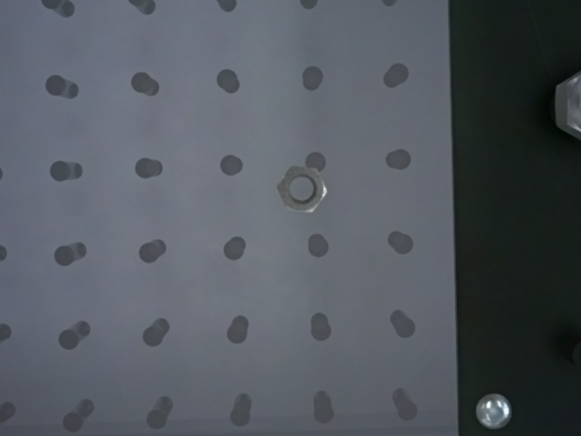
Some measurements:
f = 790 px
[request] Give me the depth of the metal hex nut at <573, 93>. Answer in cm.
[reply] Roughly 20.8 centimeters
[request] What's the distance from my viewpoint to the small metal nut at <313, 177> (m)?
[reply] Roughly 0.226 meters
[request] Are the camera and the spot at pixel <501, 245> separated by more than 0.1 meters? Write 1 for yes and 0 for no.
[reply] 1
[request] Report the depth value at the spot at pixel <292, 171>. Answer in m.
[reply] Roughly 0.226 meters
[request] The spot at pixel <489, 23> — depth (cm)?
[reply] Roughly 22.7 centimeters
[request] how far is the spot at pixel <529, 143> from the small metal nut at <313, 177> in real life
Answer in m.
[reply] Roughly 0.064 meters
